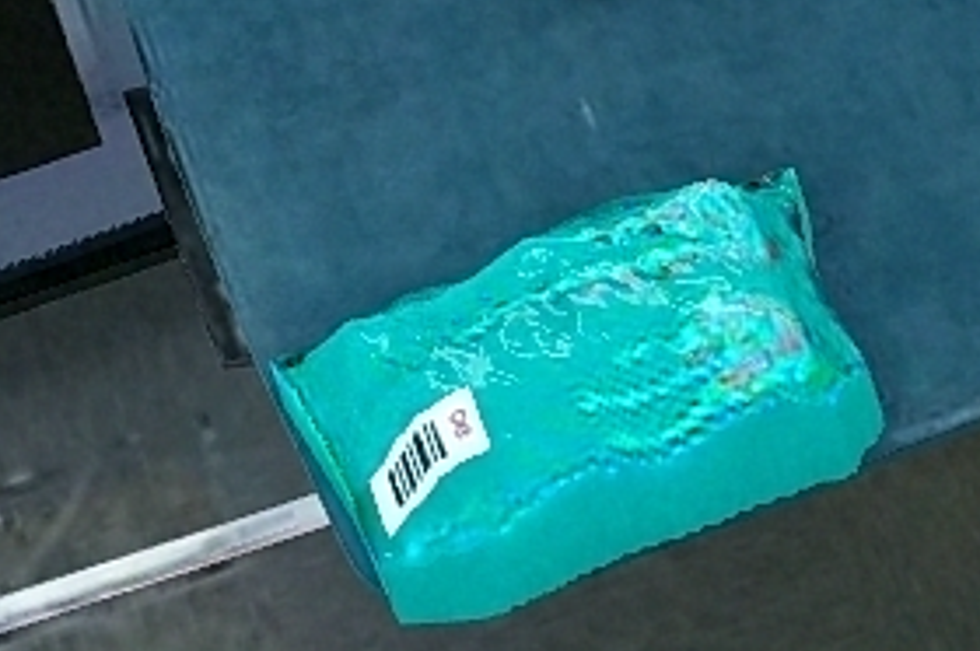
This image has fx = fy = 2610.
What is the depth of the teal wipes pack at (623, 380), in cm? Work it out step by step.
Physical span ≈ 18.9 cm
Opposite edges: (338, 493), (829, 299)
Span in the image = √((829 − 338)² + (493 − 299)²) = 528 px
Depth = focal length × physical span / span in the image = 2610 × 18.9 / 528 = 93.4 cm
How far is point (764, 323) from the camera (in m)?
0.920
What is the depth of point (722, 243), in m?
0.933
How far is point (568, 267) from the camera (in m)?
0.918
